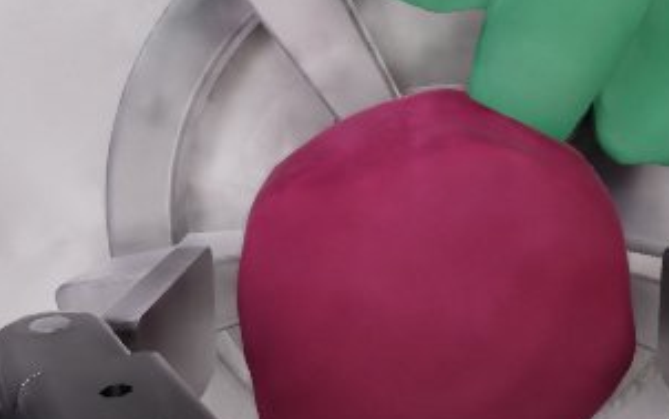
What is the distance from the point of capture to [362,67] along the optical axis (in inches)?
5.56

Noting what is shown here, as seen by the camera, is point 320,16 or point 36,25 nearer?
point 320,16

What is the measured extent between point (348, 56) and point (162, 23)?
3.8cm

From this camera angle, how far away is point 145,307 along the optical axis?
107 millimetres

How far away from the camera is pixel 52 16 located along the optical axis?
0.168 meters

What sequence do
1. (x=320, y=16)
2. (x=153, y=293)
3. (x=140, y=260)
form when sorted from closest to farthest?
(x=153, y=293) → (x=320, y=16) → (x=140, y=260)

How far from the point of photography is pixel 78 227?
177mm

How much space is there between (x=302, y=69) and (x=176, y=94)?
1.14 inches

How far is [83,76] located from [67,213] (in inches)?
1.12

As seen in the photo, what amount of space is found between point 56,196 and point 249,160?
4.2 cm

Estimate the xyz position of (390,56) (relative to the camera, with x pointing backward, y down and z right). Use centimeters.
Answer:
(-15.5, -2.9, 1.1)

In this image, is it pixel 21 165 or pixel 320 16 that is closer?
pixel 320 16

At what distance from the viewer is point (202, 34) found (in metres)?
0.155

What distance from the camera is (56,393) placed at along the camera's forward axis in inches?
2.66

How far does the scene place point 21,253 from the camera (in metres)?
0.180

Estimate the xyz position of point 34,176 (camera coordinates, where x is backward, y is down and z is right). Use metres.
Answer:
(-0.175, -0.007, -0.060)

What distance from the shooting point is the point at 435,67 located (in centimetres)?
15.3
